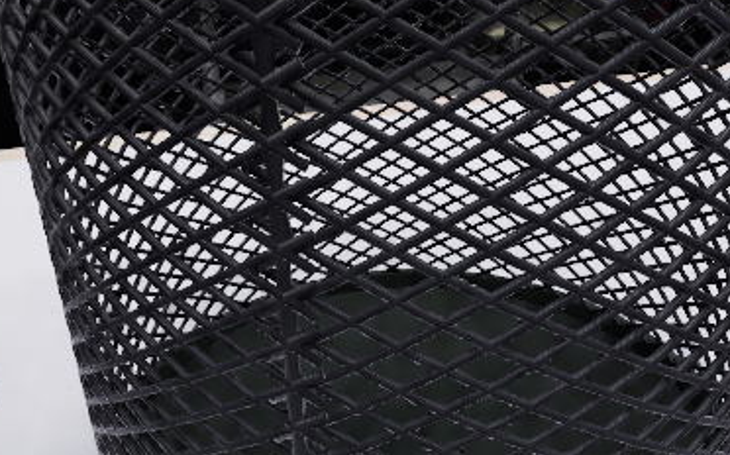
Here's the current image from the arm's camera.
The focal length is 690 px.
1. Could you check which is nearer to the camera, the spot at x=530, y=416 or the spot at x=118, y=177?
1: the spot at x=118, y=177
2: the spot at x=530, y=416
1
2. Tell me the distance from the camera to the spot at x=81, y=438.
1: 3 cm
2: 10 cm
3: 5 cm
2
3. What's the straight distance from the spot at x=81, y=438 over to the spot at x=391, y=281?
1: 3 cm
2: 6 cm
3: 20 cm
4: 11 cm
2
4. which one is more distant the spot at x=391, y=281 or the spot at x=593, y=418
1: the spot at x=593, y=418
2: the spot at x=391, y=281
2
